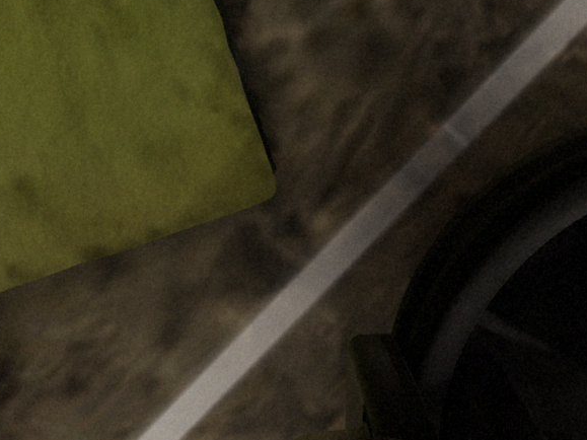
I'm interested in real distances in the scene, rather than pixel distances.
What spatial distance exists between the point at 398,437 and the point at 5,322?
4.93 inches

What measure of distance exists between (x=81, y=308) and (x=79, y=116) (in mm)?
50

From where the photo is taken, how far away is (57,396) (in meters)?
0.24

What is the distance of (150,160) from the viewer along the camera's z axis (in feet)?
0.67

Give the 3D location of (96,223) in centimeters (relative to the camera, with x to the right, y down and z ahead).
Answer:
(-3.7, 0.1, 20.7)

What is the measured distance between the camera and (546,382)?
0.16 meters

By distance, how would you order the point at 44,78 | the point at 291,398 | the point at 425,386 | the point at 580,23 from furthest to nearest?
the point at 291,398 > the point at 580,23 > the point at 44,78 > the point at 425,386

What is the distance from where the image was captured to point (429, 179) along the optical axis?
22.8cm

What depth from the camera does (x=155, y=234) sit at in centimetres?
20.8

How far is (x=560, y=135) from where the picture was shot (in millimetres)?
227

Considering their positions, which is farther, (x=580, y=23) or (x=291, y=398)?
(x=291, y=398)

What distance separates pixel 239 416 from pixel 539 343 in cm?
9.6

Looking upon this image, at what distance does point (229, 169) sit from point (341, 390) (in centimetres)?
6.3

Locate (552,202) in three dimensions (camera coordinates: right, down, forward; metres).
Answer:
(0.034, -0.002, 0.147)

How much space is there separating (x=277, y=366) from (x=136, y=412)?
3.2cm

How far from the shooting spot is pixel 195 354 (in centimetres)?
23.8

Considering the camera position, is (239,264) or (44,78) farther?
(239,264)

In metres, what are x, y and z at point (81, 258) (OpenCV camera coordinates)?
(-0.040, 0.007, 0.209)

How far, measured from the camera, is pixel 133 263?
230 mm

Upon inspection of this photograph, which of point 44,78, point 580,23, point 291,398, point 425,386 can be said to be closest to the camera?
point 425,386

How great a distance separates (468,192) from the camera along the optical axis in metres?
0.23

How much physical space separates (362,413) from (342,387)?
0.304ft

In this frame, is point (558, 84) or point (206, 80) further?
point (558, 84)
